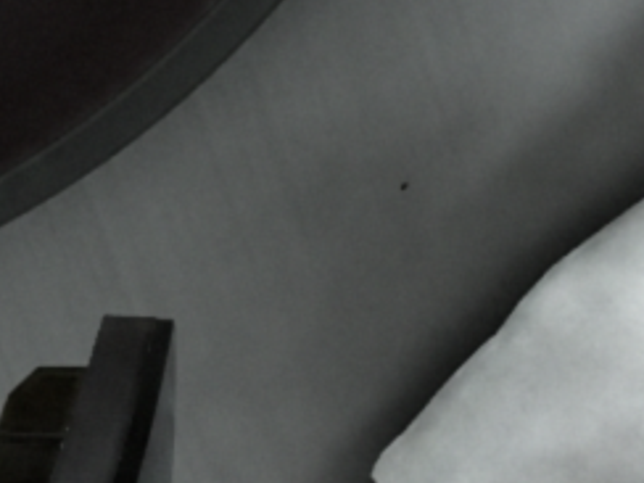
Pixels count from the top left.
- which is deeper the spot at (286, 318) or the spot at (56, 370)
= spot at (286, 318)
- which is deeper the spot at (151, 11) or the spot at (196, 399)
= spot at (196, 399)
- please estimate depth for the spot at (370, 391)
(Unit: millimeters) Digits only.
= 331
